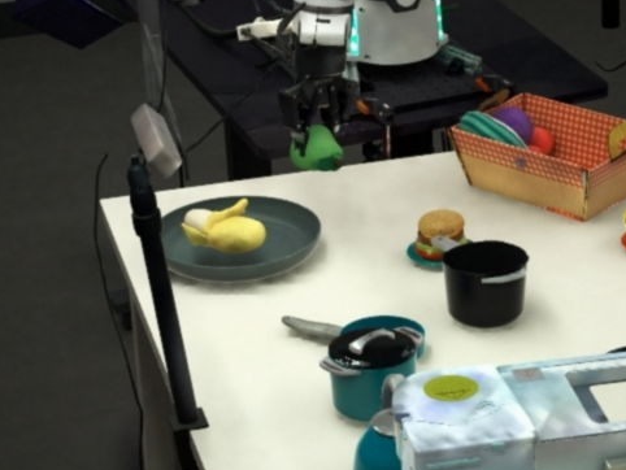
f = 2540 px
From this vantage point, how far off is the black saucepan near (481, 266)? Give it in metres. Number only.
3.49
What's the depth to the banana plush toy near (221, 227)? Give it in metres. Number only.
3.59
Which of these is closer to the viewer: the point at (82, 421) or the point at (479, 307)?
point at (479, 307)
